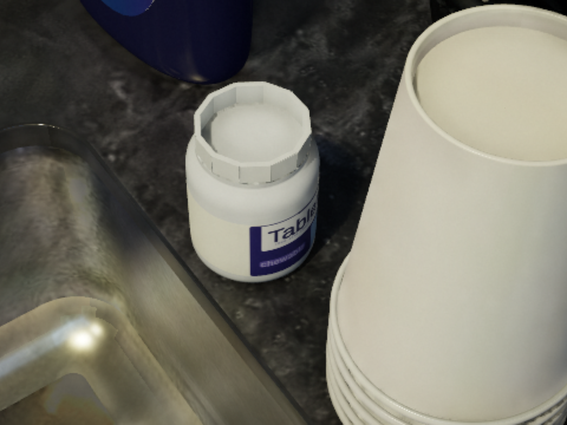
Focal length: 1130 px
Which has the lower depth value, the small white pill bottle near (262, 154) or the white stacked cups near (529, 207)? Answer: The white stacked cups
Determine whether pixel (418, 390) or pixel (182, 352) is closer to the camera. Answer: Pixel (418, 390)
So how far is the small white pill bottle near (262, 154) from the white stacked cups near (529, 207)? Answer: 0.132 m
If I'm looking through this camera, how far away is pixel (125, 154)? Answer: 0.463 m
